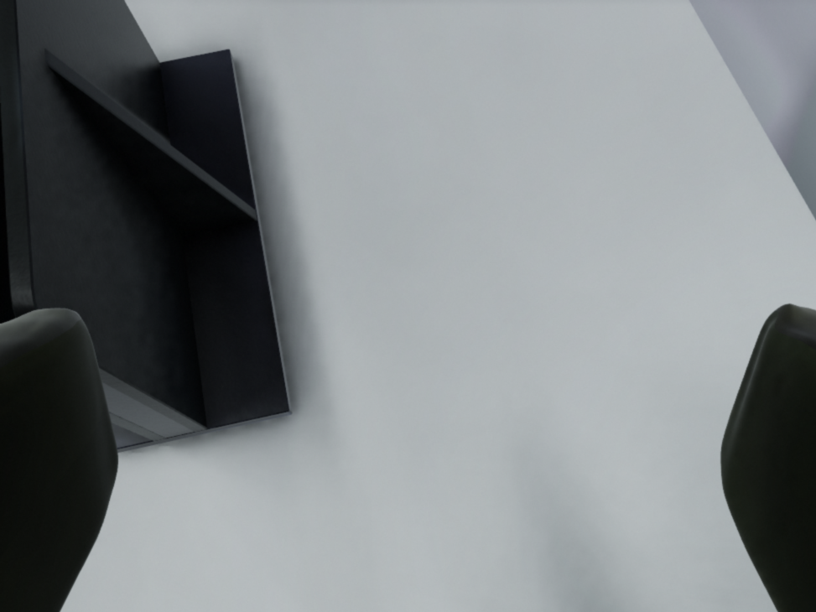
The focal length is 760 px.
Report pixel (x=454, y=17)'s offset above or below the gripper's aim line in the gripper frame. 2.7 centimetres up.
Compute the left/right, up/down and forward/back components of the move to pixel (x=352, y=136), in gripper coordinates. 3.2 centimetres to the left, 1.6 centimetres down and 24.2 centimetres forward.
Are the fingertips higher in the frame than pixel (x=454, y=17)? No.
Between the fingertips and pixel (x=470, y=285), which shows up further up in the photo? Pixel (x=470, y=285).
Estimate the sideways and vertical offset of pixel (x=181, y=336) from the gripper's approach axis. 8.5 centimetres to the left and 7.0 centimetres down.
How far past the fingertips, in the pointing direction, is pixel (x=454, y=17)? Around 28.1 centimetres.
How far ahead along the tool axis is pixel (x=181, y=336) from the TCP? Around 16.4 centimetres.
